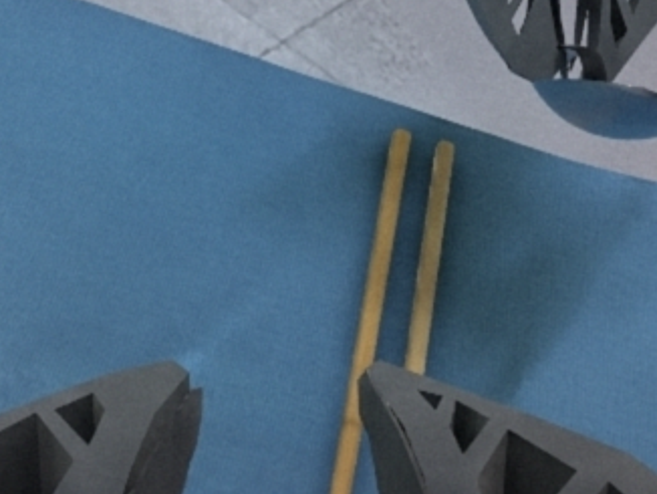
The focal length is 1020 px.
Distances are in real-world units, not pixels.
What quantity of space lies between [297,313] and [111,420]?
0.263 m

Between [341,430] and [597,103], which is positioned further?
[341,430]

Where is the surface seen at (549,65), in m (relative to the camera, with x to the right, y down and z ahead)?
(0.055, -0.045, 0.257)

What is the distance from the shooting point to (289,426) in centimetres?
33.7

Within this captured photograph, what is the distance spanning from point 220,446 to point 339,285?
82 millimetres

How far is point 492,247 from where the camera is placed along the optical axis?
0.414m

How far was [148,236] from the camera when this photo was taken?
1.213 ft

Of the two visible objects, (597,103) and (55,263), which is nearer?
(597,103)

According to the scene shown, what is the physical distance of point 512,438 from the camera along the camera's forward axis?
0.104 metres

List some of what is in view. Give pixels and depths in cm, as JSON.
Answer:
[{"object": "tan wooden chopstick", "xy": [381, 273], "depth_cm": 37.8}, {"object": "pale wooden chopstick", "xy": [432, 214], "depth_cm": 40.4}]

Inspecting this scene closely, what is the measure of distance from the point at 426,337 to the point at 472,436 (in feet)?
0.834

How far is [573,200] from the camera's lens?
448mm

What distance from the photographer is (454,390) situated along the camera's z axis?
0.119m

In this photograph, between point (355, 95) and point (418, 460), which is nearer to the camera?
point (418, 460)

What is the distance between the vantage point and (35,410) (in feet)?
0.348

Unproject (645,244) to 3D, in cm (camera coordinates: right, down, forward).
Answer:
(13.3, -0.1, 43.7)

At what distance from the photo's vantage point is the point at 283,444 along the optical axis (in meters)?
0.332

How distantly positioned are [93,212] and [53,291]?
0.038 m
